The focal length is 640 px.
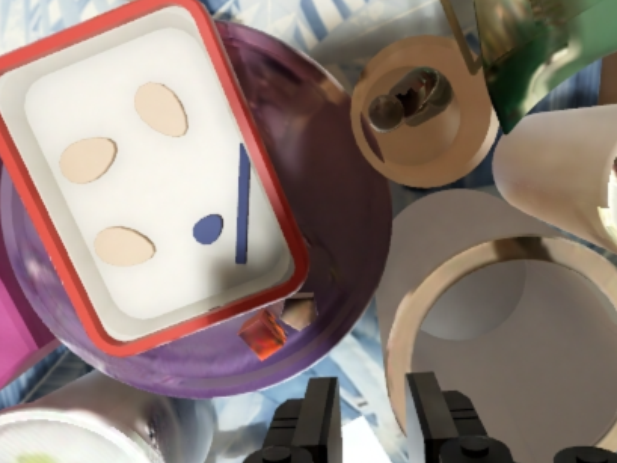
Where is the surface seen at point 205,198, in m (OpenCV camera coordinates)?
(-0.044, -0.014, 0.281)

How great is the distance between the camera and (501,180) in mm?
338

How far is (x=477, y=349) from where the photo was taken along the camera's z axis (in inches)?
13.97

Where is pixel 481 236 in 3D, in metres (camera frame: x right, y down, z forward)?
(0.063, 0.002, 0.229)

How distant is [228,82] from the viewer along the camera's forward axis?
0.841ft

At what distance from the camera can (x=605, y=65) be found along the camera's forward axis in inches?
13.56

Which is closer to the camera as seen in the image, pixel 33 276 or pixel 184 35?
pixel 184 35

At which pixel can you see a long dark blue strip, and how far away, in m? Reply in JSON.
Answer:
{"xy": [242, 258], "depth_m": 0.281}

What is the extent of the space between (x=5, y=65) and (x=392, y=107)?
0.157m

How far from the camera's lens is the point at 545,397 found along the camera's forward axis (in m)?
0.276

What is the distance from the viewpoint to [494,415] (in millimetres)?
278

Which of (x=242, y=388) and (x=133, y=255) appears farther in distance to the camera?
(x=242, y=388)

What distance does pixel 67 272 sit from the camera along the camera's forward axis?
0.275 m

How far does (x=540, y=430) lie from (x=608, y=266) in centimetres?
8.0

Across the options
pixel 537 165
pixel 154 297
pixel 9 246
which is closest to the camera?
pixel 537 165

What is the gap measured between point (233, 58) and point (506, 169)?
14.7 cm

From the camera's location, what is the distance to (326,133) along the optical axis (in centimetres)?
29.8

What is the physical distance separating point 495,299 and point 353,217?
0.388 feet
